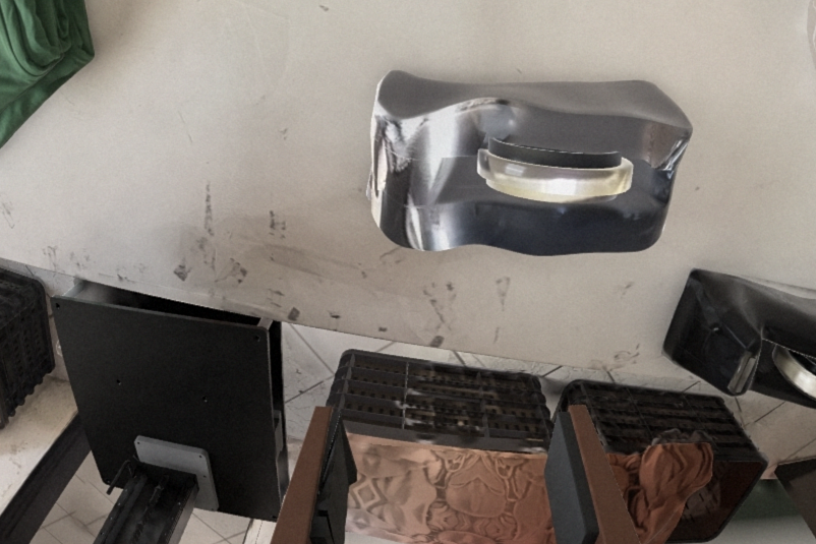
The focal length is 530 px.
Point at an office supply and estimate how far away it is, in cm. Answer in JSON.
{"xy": [533, 182], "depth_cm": 25.1}
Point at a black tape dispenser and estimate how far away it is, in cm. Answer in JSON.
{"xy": [722, 311], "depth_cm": 34.2}
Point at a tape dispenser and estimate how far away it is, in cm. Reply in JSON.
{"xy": [436, 186], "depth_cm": 30.6}
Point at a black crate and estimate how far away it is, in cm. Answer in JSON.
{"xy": [19, 350], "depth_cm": 119.2}
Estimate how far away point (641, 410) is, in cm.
129.8
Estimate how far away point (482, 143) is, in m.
0.288
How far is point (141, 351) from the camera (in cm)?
88.6
